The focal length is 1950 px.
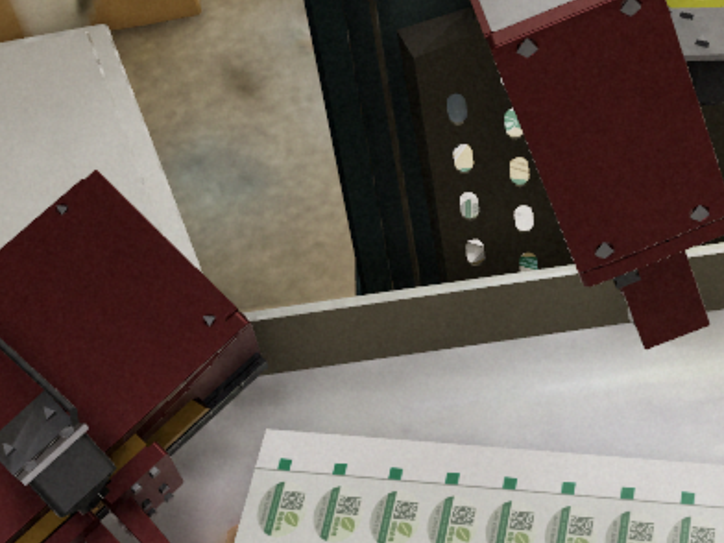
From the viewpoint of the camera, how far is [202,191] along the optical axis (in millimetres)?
1993

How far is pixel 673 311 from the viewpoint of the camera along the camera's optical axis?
0.614 metres

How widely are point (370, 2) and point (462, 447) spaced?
0.614 ft

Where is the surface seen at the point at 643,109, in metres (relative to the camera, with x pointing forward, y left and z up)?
(0.487, -0.070, 0.040)

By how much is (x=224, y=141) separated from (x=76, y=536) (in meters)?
1.405

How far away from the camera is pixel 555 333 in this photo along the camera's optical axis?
0.744 meters

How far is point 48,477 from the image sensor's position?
62.3 cm

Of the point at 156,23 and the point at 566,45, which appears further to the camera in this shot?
the point at 156,23

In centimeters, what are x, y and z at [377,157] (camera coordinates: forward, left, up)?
(85.3, -0.7, 5.0)

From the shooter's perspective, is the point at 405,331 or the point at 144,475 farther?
the point at 405,331

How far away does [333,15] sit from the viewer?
2.571 feet

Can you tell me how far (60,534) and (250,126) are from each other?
4.641 ft

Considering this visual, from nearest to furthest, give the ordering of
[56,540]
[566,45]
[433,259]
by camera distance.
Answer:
[566,45] → [56,540] → [433,259]

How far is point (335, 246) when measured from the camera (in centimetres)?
191.5

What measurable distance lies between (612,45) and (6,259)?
28.6cm

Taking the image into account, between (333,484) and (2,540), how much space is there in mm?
123

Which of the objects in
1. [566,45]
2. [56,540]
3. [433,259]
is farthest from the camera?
[433,259]

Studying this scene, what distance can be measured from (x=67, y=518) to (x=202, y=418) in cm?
6.3

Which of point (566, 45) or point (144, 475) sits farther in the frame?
point (144, 475)

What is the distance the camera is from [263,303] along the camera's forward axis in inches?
74.03

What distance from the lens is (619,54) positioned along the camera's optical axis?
47.6cm

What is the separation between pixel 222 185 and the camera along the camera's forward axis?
199.3 centimetres

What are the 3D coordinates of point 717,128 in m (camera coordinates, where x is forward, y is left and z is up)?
(0.829, -0.151, 0.061)
